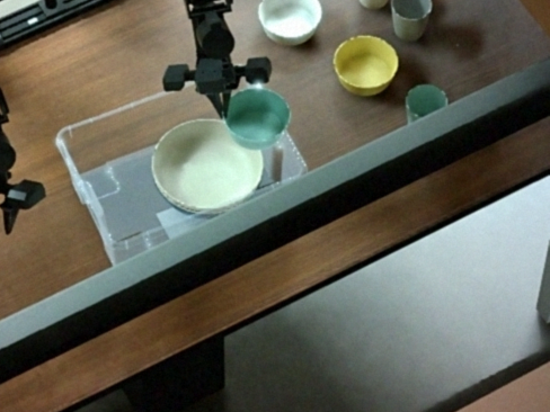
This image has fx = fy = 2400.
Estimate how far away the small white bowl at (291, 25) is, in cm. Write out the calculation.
Real size ≈ 11.8 cm
Edge pixels: (259, 16), (321, 16)
Apparent size = 321 - 259 = 62 px
Distance from the camera = focal length × real size / apparent size = 2400 × 11.8 / 62 = 456.8 cm
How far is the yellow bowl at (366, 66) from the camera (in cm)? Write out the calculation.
Real size ≈ 12.1 cm
Edge pixels: (336, 51), (392, 78)
Apparent size = √((392 - 336)² + (78 - 51)²) = 62 px
Distance from the camera = focal length × real size / apparent size = 2400 × 12.1 / 62 = 468.4 cm
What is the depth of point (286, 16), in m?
4.619
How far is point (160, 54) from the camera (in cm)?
457.9
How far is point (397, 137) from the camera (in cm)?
399.2
